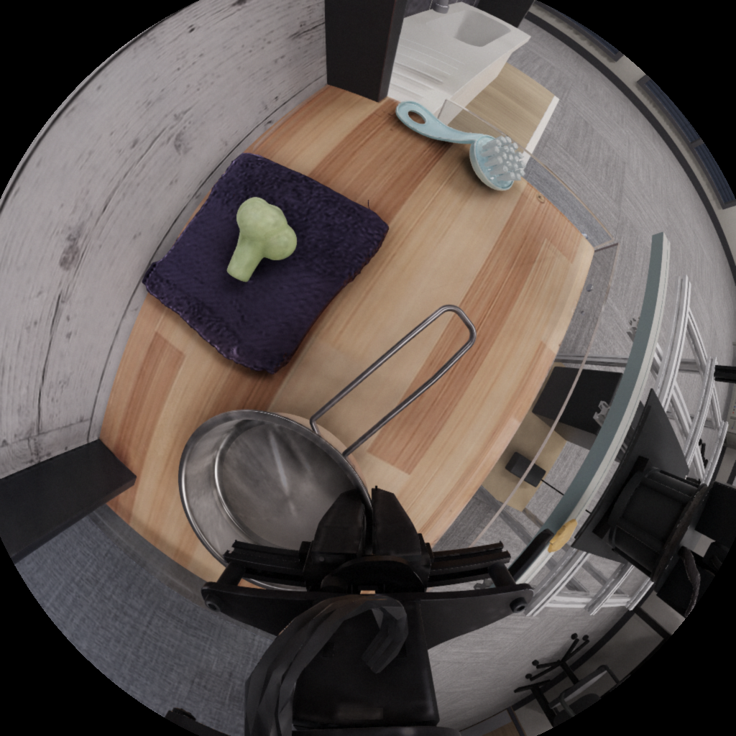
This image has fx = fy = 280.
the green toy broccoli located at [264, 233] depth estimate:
111 millimetres.
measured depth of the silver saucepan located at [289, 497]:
132 millimetres.
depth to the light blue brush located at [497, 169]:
128 millimetres.
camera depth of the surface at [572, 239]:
158 millimetres.
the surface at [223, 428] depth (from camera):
122 millimetres.
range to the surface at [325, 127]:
139 millimetres.
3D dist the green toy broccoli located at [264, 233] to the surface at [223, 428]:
95 millimetres.
